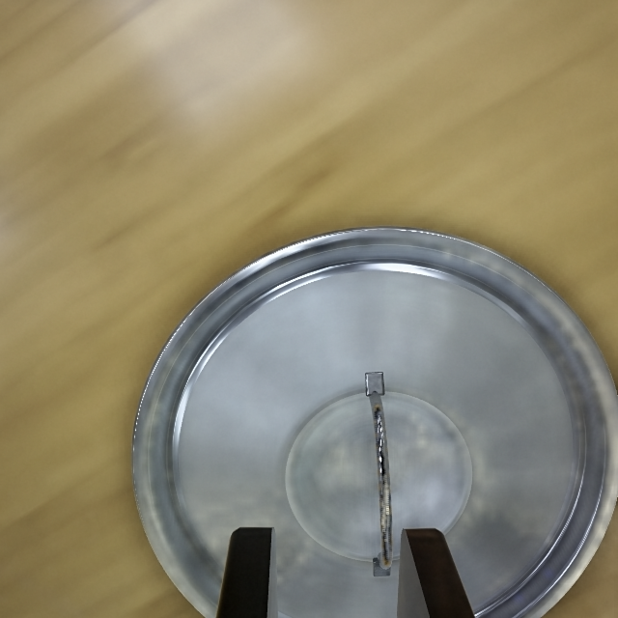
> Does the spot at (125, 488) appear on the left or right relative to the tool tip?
Left, as far as I can tell.
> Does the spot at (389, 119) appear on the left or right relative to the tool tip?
Right, as far as I can tell.
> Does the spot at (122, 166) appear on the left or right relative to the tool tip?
Left, as far as I can tell.
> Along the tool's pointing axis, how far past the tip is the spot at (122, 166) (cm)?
It's 5.3 cm.
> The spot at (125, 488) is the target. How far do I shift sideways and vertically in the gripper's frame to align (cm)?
Aligning the claw with the spot at (125, 488) in the gripper's own frame takes 5.3 cm left and 1.4 cm down.
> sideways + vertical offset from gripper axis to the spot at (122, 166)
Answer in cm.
It's 4.8 cm left and 6.7 cm up in the gripper's frame.
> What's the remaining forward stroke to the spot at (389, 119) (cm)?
Still 5.4 cm.
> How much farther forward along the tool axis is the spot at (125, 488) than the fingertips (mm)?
51 mm in the pointing direction.
